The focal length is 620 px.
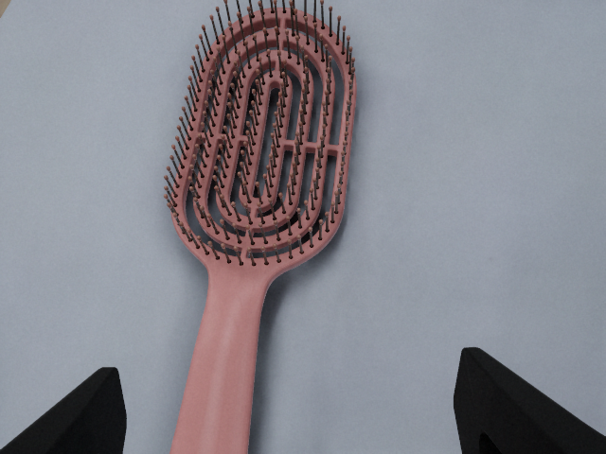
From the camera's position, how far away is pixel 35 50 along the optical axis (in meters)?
0.291

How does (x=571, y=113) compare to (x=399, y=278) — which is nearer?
(x=399, y=278)

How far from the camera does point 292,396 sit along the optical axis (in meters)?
0.228

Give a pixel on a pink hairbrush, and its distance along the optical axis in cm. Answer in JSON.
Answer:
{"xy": [205, 392], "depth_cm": 20.6}

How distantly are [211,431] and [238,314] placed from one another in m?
0.040

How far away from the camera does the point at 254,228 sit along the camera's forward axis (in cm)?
23.9

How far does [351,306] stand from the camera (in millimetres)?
240

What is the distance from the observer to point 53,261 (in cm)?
25.1

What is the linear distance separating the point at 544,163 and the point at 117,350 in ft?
0.622

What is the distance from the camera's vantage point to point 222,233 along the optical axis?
0.780ft

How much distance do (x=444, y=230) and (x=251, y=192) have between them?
0.262 ft

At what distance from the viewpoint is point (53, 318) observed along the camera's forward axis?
242 mm

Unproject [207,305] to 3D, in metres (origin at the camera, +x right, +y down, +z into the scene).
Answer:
(-0.034, 0.028, 0.220)

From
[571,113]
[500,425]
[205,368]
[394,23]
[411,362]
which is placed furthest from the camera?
[394,23]

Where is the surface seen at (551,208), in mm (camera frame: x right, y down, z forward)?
(102, -8, 253)

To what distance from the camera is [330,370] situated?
0.232m

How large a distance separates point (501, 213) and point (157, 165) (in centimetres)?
14.6

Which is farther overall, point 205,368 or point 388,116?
point 388,116
